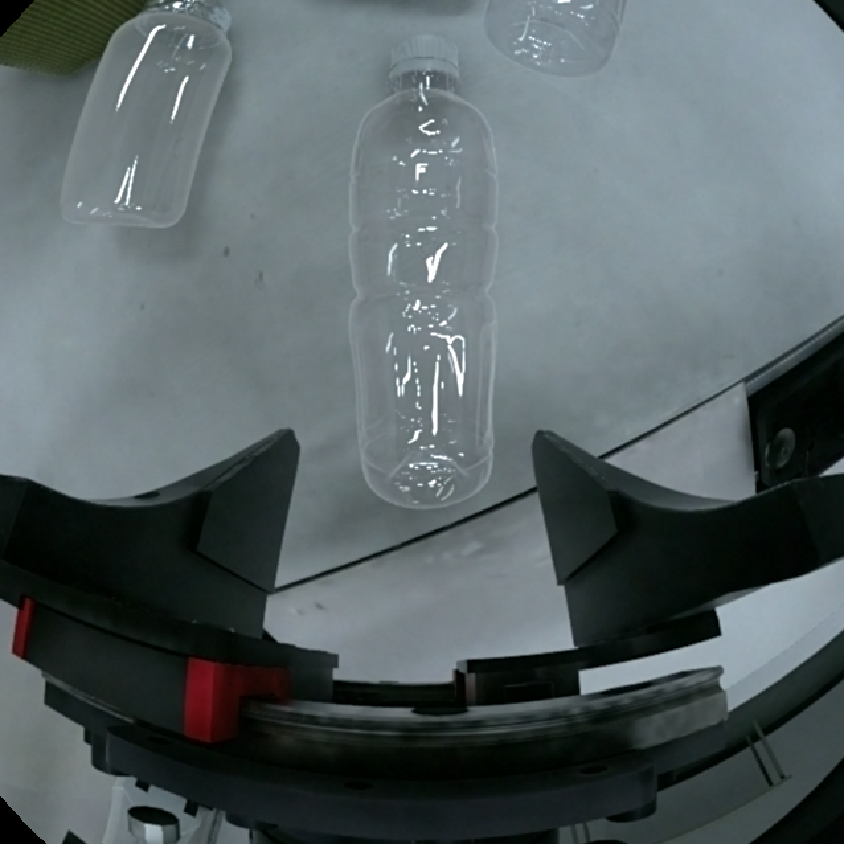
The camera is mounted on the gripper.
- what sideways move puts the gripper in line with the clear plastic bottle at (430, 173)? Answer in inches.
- right by 0.3 inches
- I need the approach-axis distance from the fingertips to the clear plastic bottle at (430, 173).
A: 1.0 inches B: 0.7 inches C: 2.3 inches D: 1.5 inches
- C
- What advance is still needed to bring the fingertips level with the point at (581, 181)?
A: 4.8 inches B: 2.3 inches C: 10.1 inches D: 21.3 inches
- A
